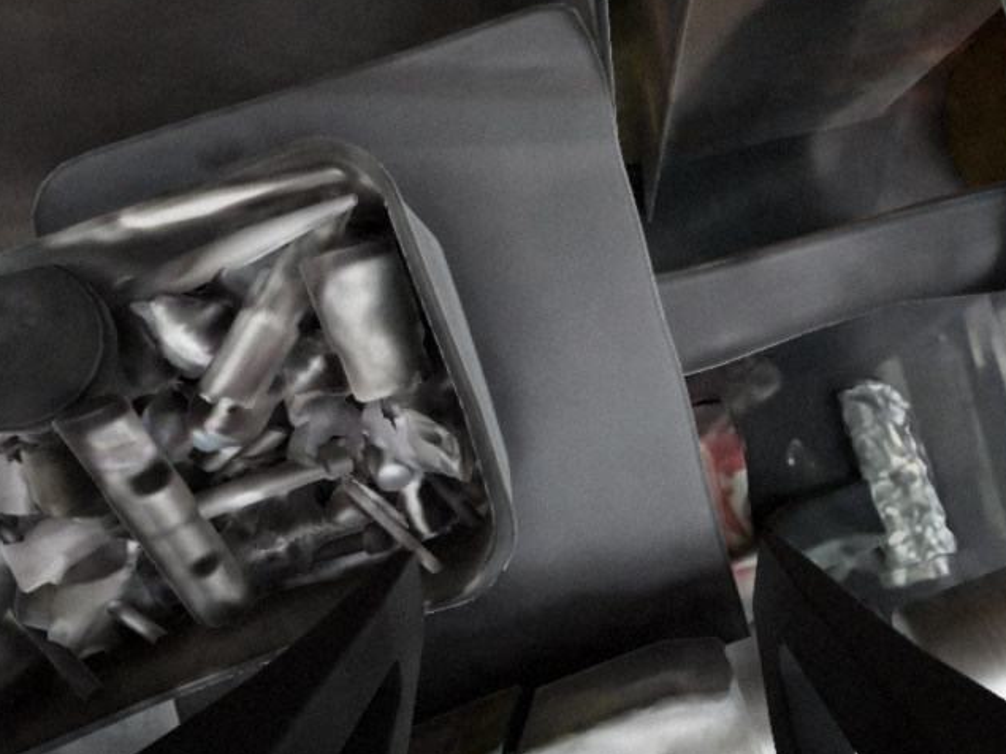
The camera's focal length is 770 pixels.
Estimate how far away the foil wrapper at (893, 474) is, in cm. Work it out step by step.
Actual span ~ 17.0 cm
Edges: (860, 383), (925, 561)
Span in the image = sqrt((925 - 860)**2 + (561 - 383)**2) = 189 px
Depth = focal length * actual span / span in the image = 770 * 17.0 / 189 = 69.3 cm
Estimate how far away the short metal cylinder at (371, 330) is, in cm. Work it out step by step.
Actual span ~ 3.7 cm
Edges: (344, 245), (393, 394)
Span in the image = sqrt((393 - 344)**2 + (394 - 245)**2) = 157 px
Depth = focal length * actual span / span in the image = 770 * 3.7 / 157 = 18.1 cm
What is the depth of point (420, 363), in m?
0.189
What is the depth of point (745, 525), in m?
0.698
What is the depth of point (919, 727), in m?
0.062
